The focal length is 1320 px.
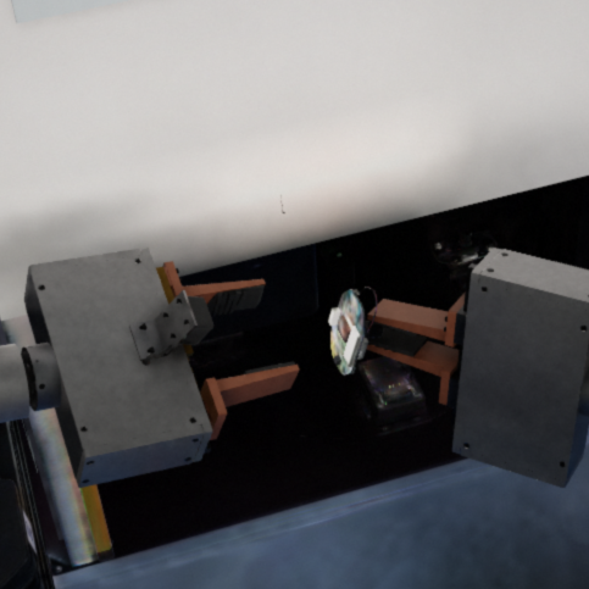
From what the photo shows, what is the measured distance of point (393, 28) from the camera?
0.92 m

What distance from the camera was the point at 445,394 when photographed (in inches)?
36.08

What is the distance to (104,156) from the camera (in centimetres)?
91.9

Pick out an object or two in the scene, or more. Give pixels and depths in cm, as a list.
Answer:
- yellow light curtain post (101,549): 119.7 cm

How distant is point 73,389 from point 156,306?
0.09 m

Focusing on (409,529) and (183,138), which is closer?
(183,138)

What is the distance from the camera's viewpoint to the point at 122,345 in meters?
0.85

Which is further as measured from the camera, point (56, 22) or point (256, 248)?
point (256, 248)

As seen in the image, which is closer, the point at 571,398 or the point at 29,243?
the point at 571,398

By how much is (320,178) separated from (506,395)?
223 millimetres

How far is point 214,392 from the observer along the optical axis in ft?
2.79

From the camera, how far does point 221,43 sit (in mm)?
887

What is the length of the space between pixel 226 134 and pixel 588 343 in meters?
0.29

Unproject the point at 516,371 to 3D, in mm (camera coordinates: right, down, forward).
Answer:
(147, 51, 878)

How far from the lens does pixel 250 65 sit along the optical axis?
0.91m

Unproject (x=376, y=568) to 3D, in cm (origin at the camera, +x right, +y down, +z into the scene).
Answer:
(7.7, 25.9, 125.2)

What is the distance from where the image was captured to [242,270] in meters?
1.22

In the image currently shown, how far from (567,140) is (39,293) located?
0.44 m
